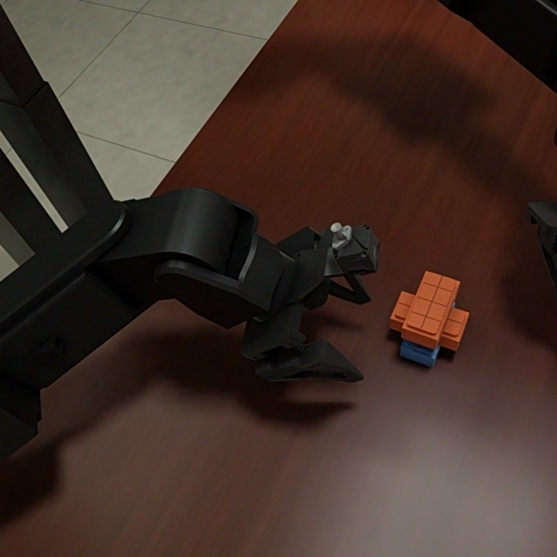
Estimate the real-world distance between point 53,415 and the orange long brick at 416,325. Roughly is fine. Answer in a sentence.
I'd say 36 cm.
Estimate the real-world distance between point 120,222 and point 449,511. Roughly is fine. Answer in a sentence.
I'd say 35 cm.
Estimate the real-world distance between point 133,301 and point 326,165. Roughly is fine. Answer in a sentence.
I'd say 32 cm.
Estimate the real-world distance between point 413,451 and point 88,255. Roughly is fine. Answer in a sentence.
I'd say 32 cm.
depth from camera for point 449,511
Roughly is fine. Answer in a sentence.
That's 49 cm.
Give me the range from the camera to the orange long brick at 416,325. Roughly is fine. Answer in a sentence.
The orange long brick at 416,325 sits about 51 cm away.
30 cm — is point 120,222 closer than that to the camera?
no
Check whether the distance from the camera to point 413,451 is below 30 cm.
no
